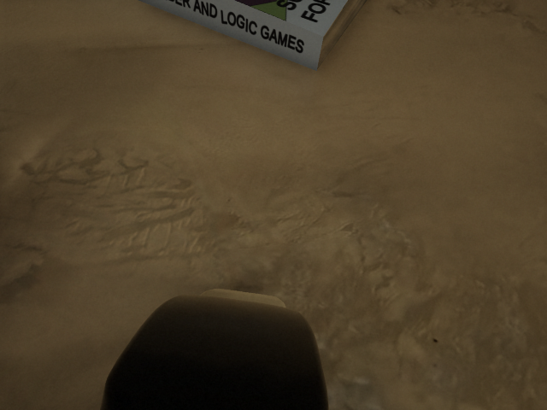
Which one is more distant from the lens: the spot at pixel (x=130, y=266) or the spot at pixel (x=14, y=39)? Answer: the spot at pixel (x=14, y=39)
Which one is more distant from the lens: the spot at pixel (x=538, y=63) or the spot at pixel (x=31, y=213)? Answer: the spot at pixel (x=538, y=63)
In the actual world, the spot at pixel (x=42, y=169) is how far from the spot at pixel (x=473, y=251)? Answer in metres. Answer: 0.194 m
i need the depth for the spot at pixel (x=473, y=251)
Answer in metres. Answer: 0.253 m
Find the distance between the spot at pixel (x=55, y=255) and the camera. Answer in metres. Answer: 0.232 m
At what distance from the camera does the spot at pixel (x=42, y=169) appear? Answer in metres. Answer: 0.257 m
